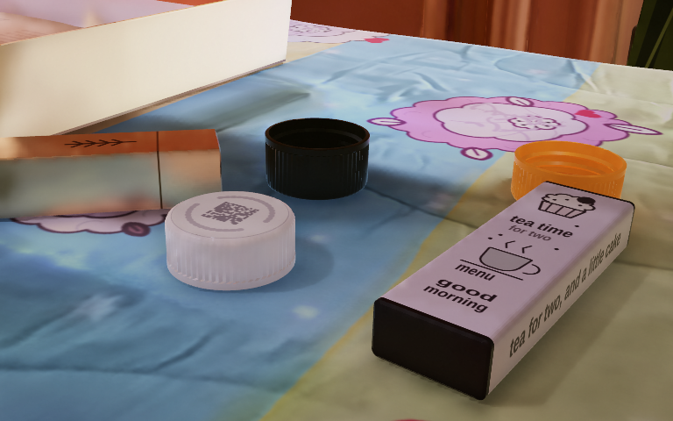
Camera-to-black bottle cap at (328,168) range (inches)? Close to 8.5 inches.
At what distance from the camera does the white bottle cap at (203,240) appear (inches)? The white bottle cap at (203,240) sits about 6.6 inches away.
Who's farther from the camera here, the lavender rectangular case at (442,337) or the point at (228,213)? It's the point at (228,213).
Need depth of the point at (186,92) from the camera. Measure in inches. Somewhere near 12.5 inches.
